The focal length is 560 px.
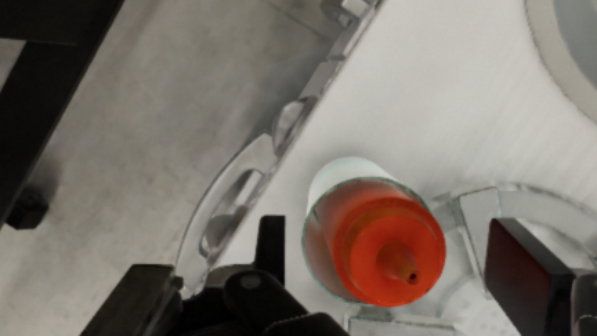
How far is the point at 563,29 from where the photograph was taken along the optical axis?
0.293m

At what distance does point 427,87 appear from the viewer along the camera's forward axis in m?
0.253

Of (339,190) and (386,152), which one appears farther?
(386,152)

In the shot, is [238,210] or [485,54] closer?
[485,54]

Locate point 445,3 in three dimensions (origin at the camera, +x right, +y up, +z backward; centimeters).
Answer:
(6.4, 7.2, -24.7)

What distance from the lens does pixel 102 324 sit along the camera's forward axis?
95mm

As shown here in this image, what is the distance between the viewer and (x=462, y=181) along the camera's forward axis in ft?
0.857

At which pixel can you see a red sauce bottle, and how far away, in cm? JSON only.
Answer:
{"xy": [364, 241], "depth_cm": 16.7}

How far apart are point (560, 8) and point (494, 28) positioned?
7.1 cm

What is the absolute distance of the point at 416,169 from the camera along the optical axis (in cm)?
26.0

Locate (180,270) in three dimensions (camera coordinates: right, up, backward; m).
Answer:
(-0.083, -0.072, -0.388)

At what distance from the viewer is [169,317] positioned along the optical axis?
0.106m

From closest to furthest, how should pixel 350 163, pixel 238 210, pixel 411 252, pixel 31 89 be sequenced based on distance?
pixel 411 252
pixel 350 163
pixel 238 210
pixel 31 89

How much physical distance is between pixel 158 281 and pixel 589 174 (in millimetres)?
220

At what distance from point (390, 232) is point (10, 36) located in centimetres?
40.2

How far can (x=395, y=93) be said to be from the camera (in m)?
0.254

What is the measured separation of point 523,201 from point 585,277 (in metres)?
0.132

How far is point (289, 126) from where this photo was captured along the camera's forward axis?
30.2cm
